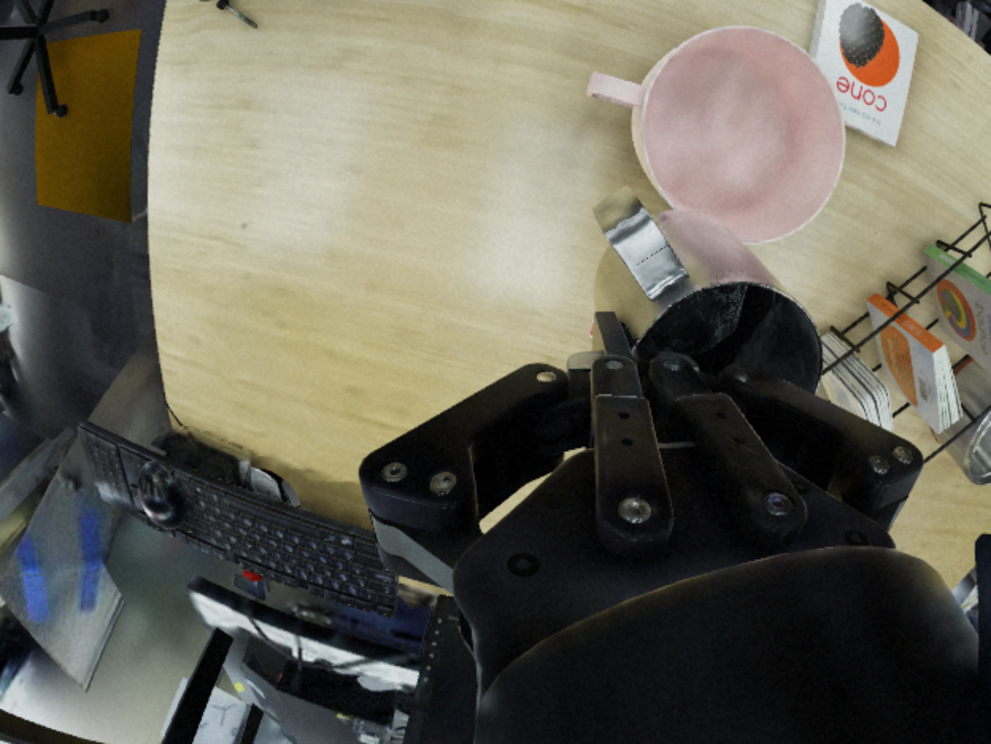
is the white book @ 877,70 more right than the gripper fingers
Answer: Yes
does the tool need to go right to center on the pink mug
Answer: Yes
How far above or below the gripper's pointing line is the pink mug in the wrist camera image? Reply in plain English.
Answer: Shift 2.8 inches up to line up.
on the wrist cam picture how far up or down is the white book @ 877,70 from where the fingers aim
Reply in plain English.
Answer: Looks like 5.6 inches up.
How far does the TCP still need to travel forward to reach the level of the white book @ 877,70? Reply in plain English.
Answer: 6.8 inches or so.
